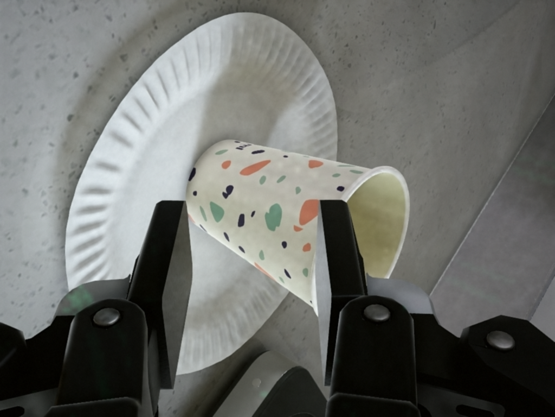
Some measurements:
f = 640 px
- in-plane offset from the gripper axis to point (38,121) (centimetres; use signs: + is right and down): (-10.4, 3.3)
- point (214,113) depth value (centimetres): 37.6
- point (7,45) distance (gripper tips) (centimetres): 17.9
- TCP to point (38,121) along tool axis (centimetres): 14.8
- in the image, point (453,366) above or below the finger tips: below
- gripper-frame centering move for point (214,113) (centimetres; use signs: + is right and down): (-3.2, 6.1)
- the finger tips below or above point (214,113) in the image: below
